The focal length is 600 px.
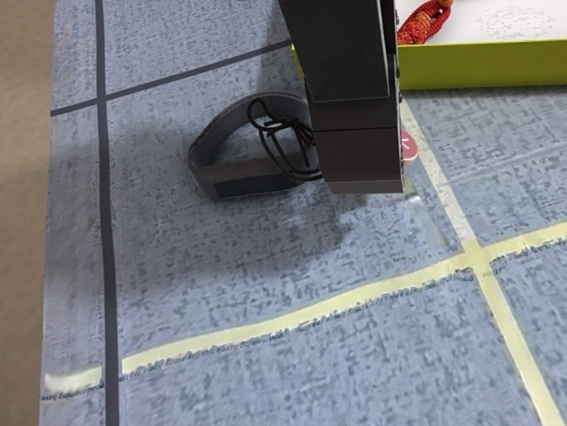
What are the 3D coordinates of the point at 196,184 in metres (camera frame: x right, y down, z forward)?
(-0.044, -0.015, 0.303)

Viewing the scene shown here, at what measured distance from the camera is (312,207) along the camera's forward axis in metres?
0.288

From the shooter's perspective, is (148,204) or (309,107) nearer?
(309,107)

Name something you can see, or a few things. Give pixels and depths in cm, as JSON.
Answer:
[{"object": "black hair tie", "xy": [295, 125], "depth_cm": 25.8}, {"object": "red braided bracelet", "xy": [411, 27], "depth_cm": 32.2}]

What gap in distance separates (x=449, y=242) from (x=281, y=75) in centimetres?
14.4

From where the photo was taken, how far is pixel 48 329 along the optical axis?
0.279 meters

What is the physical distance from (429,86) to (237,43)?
12.4 centimetres

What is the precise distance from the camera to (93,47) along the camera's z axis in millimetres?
398

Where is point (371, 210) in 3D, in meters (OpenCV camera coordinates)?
(0.041, -0.001, 0.280)

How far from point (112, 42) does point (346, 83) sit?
271mm

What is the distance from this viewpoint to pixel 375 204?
28.2 cm

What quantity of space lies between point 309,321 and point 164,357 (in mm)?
64

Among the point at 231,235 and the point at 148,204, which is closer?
the point at 231,235

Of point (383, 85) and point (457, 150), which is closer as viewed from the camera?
point (383, 85)

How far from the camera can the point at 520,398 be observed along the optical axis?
0.725 feet

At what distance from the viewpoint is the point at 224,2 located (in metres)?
0.397

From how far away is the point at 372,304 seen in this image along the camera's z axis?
25.4 centimetres

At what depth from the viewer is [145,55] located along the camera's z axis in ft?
1.253
